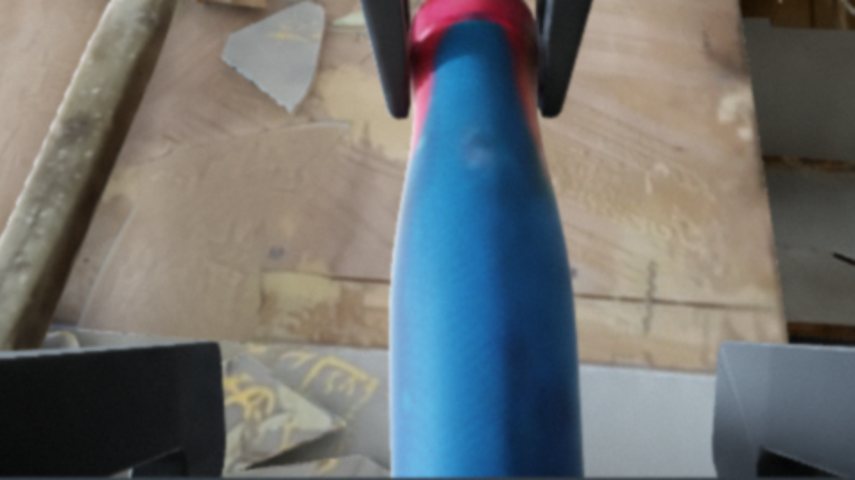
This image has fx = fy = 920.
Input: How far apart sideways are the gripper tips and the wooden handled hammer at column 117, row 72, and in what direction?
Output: 128 millimetres to the left
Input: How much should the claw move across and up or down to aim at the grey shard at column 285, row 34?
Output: 72 millimetres to the left; 21 millimetres up
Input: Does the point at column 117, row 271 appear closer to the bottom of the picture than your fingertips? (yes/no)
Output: No
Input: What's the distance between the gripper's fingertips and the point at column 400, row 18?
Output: 78 millimetres
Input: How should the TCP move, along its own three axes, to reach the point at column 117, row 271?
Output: 121 millimetres to the left; 58 millimetres down; 219 millimetres forward
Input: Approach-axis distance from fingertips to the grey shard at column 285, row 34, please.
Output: 301 millimetres
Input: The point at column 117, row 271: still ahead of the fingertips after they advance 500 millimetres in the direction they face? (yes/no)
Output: No
